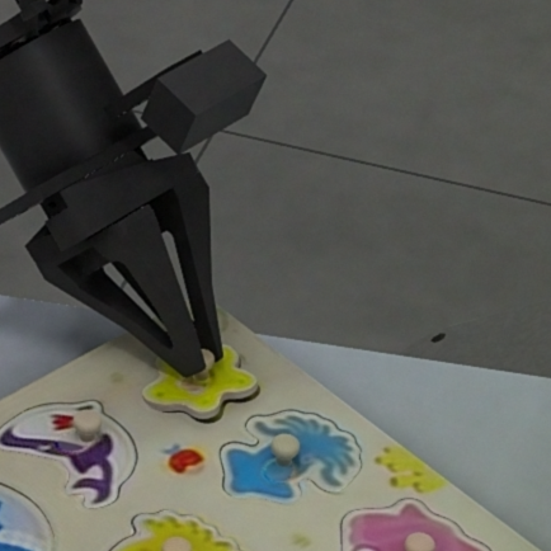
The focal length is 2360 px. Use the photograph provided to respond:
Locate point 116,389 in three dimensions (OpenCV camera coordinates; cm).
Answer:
(-6.8, 4.8, 100.4)

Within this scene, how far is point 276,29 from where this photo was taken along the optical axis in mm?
2647

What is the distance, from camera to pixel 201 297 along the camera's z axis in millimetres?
996

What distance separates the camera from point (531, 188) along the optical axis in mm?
2435

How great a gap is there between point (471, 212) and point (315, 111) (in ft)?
0.758

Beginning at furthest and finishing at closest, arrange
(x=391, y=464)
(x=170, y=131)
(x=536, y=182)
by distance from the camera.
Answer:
1. (x=536, y=182)
2. (x=391, y=464)
3. (x=170, y=131)

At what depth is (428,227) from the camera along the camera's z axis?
2.370m

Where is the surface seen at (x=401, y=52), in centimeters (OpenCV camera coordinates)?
(14.1, -24.8, 262.5)

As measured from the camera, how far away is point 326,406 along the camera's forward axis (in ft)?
3.299

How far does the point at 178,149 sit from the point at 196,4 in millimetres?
1778

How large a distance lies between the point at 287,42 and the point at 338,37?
59 millimetres

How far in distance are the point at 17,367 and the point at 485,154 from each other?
59.02 inches

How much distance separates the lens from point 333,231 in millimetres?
2355

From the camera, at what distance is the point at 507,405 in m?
1.027

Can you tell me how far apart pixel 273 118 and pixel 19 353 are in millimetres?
1491

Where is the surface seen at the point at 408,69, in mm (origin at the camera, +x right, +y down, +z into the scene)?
(146, -227, 2599)

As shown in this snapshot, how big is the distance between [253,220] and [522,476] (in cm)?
138.4

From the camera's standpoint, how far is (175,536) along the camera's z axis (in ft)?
3.084

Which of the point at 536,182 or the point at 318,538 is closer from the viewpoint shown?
the point at 318,538

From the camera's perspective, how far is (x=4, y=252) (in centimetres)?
229.7

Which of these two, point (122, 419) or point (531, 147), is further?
point (531, 147)

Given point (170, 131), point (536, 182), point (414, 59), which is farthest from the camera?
point (414, 59)

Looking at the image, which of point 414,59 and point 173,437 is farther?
point 414,59
